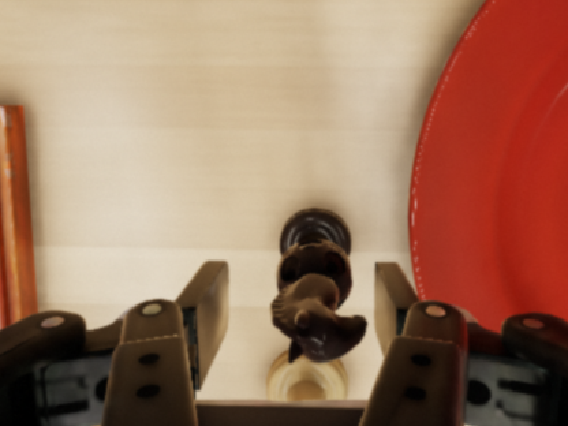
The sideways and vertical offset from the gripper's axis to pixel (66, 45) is 10 centimeters left and 8 centimeters up.
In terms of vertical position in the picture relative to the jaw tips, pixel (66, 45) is further up.
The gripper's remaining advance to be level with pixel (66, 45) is 6 centimeters.
